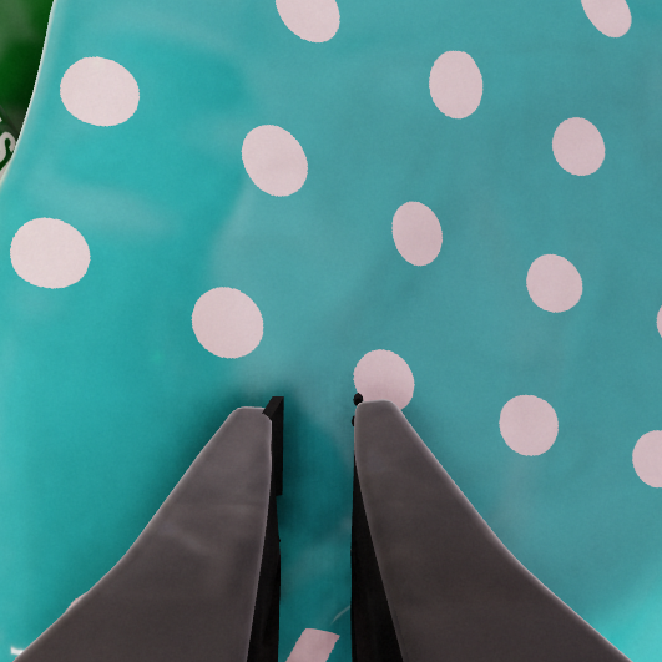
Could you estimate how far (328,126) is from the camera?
101mm

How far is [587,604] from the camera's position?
11.3 centimetres

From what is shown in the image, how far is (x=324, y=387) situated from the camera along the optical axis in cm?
10.0

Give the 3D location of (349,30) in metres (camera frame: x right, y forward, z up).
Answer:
(0.002, 0.103, 0.037)

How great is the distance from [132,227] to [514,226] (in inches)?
1.99

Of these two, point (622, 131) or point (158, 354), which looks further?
point (622, 131)

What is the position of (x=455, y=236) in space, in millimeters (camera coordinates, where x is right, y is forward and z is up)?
(16, 110, 13)

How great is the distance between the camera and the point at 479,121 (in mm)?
110

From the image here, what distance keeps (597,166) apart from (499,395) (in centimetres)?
3.6

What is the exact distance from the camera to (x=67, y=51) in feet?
0.319

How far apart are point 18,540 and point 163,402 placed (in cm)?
2.3

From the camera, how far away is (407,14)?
0.346 feet

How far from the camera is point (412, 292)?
0.352 feet

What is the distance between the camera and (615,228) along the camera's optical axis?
0.382 ft

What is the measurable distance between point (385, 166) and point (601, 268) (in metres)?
0.034

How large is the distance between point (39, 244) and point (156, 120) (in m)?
0.020

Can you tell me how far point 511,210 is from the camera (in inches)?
4.41

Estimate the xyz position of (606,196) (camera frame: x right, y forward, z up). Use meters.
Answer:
(0.039, 0.117, 0.019)

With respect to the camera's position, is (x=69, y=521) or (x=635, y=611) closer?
(x=69, y=521)

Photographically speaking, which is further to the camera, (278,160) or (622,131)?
(622,131)

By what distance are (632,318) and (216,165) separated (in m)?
0.062
